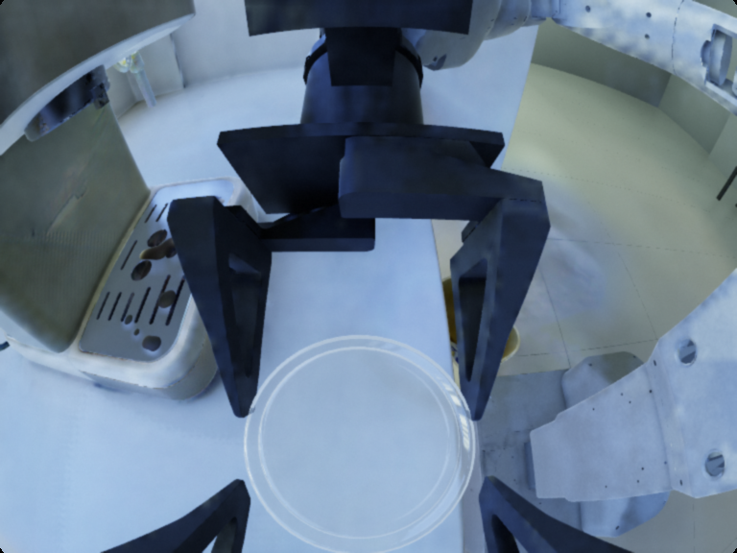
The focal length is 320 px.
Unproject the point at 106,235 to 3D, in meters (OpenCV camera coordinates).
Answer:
(-0.211, -0.033, 0.191)

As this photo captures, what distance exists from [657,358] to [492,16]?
0.389 m

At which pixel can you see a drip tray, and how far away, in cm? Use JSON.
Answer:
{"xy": [135, 337], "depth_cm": 15.7}

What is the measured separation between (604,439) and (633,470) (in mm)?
85

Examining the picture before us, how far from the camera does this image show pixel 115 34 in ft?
0.232

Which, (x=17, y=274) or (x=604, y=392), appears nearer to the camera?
(x=17, y=274)

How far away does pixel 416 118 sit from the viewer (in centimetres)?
11.6

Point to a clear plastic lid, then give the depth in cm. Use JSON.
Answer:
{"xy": [336, 410], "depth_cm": 10.5}

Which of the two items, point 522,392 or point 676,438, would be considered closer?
point 676,438

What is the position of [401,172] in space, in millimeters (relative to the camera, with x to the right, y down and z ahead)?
(10, -33, 96)

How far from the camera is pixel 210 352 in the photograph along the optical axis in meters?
0.179

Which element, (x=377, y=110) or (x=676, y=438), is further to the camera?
(x=676, y=438)

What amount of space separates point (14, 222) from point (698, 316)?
0.534 m

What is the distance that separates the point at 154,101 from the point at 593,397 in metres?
0.713

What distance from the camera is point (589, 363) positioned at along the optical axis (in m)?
0.639

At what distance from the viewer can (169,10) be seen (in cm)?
9.8

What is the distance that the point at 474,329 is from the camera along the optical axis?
0.127 meters

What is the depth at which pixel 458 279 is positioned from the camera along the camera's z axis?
0.140 m

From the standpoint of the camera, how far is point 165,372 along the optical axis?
0.147 meters
